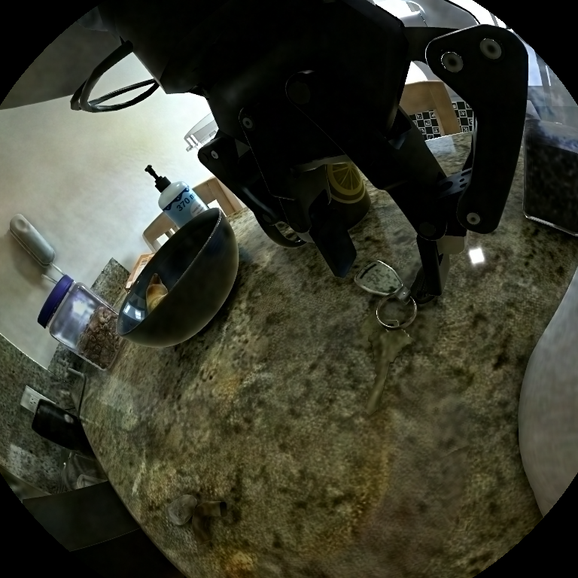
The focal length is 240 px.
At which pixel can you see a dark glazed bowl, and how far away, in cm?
[213, 253], 19.5 cm

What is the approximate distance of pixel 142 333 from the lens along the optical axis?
0.585ft

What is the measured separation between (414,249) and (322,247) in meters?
0.080

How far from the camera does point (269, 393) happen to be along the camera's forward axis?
145 millimetres

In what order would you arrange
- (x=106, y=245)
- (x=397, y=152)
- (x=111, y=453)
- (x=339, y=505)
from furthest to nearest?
(x=106, y=245) > (x=111, y=453) > (x=339, y=505) > (x=397, y=152)

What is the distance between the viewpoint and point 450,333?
4.15 inches

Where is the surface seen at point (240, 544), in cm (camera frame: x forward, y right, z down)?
(7.9, -2.9, 15.2)

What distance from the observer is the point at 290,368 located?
0.150 meters

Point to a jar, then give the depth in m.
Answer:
(95, 336), 0.316 m

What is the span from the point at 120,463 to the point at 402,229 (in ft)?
1.254

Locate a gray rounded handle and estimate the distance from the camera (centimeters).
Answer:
(36, 247), 40.5 centimeters

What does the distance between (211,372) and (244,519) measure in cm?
12.4

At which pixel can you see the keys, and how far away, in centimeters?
(395,339), 12.1 centimeters

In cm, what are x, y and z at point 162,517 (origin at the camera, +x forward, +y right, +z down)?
(10.7, -10.3, 18.7)

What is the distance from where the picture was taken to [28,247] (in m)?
0.383

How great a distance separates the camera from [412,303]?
0.130 m

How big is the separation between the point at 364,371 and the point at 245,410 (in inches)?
3.33

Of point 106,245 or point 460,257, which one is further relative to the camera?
point 106,245

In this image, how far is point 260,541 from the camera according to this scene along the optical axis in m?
0.077

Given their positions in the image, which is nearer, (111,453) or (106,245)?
(111,453)

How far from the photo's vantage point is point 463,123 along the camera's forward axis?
0.343 m
